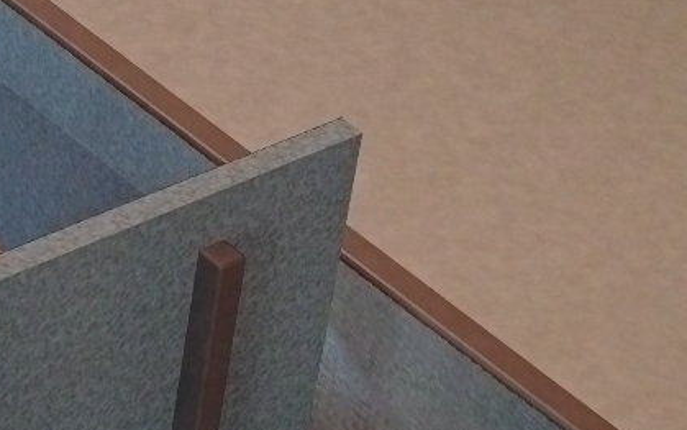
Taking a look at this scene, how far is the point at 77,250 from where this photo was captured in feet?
6.075

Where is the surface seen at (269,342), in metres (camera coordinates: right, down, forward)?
(-0.048, 0.082, 2.045)

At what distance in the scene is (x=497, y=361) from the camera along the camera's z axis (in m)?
2.184

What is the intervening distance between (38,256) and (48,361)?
0.267ft

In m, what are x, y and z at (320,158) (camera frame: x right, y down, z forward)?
(-0.014, -0.035, 1.976)

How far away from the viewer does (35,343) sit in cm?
187.0

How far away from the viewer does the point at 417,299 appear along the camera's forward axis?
222.9 cm

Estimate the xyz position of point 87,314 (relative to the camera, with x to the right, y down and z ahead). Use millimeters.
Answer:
(-153, 59, 1891)

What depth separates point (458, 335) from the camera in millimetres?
2201

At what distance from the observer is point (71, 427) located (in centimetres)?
194.1

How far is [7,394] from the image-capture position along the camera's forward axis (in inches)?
73.92

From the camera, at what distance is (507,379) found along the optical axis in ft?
7.122

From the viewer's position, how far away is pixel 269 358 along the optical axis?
2.055 metres
